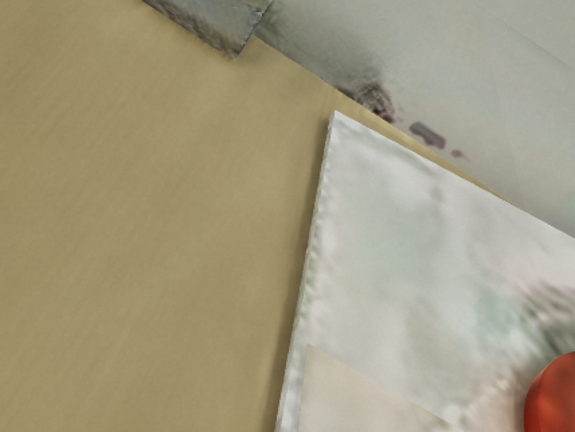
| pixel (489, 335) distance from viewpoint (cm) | 39 |
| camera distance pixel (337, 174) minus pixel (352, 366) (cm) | 7 |
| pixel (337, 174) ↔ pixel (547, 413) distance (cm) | 11 |
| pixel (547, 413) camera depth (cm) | 36 |
